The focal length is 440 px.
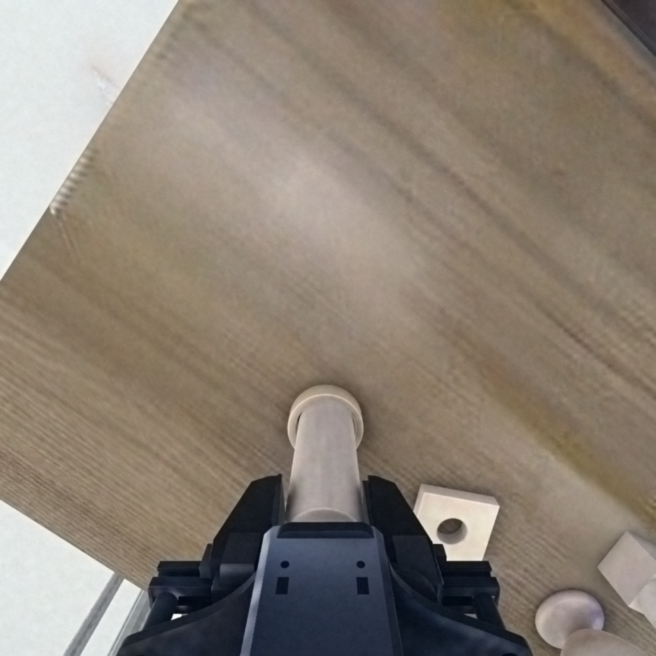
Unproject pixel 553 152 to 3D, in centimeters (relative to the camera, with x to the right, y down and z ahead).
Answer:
(11.2, -8.7, 22.1)

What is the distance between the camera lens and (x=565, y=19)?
20.8cm

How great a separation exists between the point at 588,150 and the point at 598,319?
8.8cm

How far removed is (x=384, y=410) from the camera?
0.827 feet

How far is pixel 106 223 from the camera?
229mm

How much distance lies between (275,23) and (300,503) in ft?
0.694

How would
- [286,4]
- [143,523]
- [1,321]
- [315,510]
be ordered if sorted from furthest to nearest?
1. [143,523]
2. [1,321]
3. [286,4]
4. [315,510]

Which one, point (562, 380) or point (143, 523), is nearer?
point (562, 380)

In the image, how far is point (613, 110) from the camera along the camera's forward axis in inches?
8.54

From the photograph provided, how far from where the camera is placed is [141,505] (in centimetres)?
26.6

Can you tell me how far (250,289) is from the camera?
9.32 inches

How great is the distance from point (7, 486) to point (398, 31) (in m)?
0.328

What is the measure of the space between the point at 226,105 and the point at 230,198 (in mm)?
44

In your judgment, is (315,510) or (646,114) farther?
(646,114)

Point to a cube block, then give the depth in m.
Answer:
[633,574], 0.253 m

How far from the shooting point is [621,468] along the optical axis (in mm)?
261

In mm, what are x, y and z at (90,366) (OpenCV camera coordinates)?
(-132, 21, 246)

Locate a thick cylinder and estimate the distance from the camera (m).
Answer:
[323,439], 0.192 m

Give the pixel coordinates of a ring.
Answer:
(355, 411)

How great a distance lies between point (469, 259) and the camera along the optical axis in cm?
23.3
